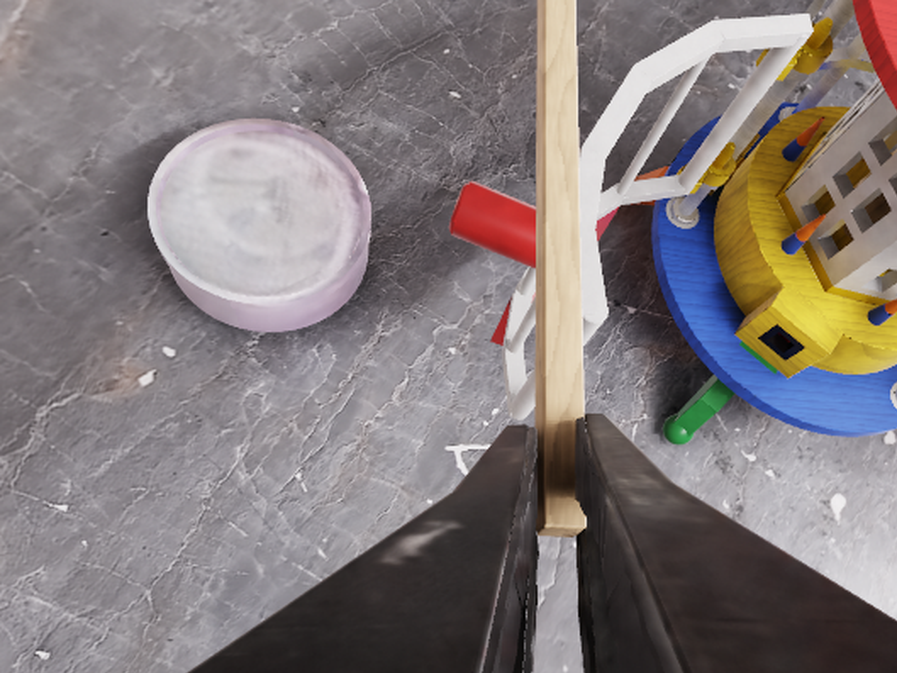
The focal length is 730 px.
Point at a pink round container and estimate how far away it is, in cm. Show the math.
Position in the image: (265, 236)
Endpoints: (149, 225), (371, 225)
Size in pixels = 371 - 149 = 222 px
Physical size ~ 8.5 cm
Distance = focal length * physical size / size in pixels = 730 * 8.5 / 222 = 28.0 cm
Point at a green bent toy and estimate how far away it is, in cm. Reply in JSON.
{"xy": [699, 414], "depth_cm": 33.5}
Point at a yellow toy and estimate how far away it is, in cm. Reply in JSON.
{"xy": [762, 258], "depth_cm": 29.3}
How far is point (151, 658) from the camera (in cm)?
27.6
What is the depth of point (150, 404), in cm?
30.1
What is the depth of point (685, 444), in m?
0.356
